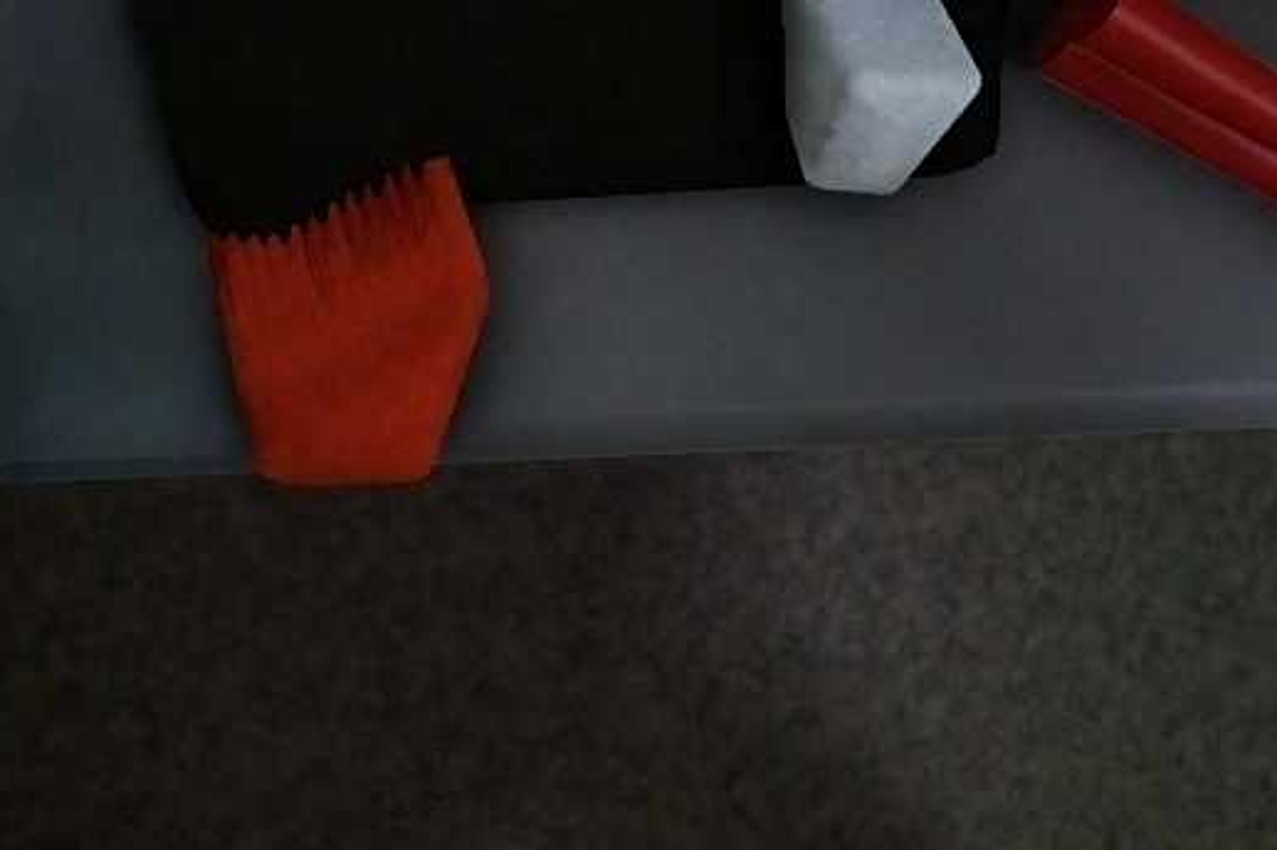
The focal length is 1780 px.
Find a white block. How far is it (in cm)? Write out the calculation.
Position in the image: (912, 70)
Opposite edges: (785, 97), (972, 97)
Size in the image = 972 - 785 = 187 px
Actual size: about 4.1 cm
Distance = focal length * actual size / size in the image = 1780 * 4.1 / 187 = 39.0 cm
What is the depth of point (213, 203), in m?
0.369
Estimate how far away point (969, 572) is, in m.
0.905
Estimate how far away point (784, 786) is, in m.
0.885
